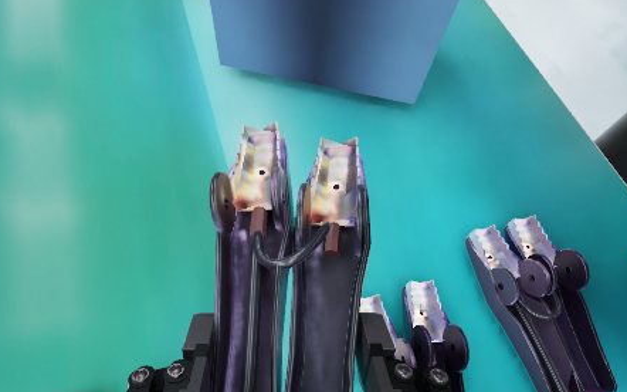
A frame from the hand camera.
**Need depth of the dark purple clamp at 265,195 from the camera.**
about 16.1 centimetres

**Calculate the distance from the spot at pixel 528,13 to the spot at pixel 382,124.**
about 172.6 centimetres

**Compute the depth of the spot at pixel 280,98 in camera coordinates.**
about 34.8 centimetres

